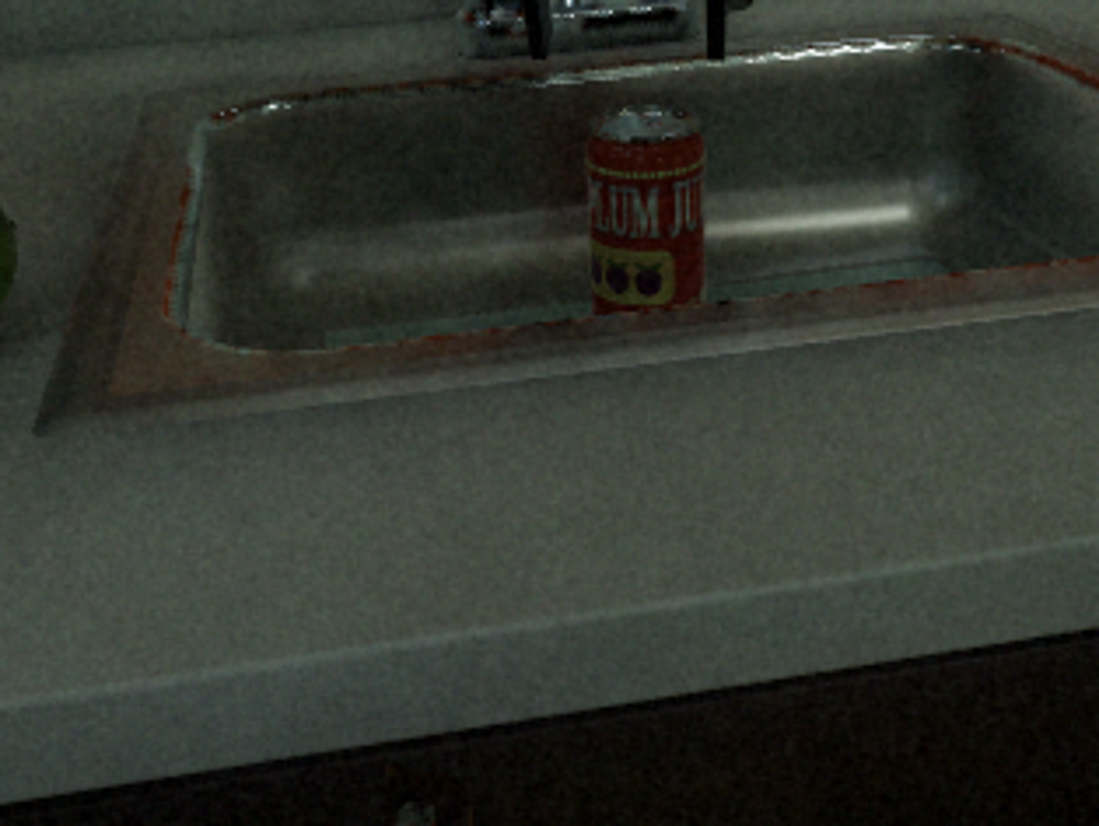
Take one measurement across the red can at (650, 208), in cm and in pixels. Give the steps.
True span ≈ 5.4 cm
Edges: (588, 211), (703, 207)
Span in the image = √((703 - 588)² + (211 - 207)²) = 115 px
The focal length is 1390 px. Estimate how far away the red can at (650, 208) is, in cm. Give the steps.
Distance from the camera = focal length × true span / span in the image = 1390 × 5.4 / 115 = 65.3 cm
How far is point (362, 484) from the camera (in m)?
0.353
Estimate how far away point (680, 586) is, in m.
0.306
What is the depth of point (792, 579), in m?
0.306
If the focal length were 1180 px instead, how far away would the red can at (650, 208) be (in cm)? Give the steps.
Distance from the camera = focal length × true span / span in the image = 1180 × 5.4 / 115 = 55.4 cm
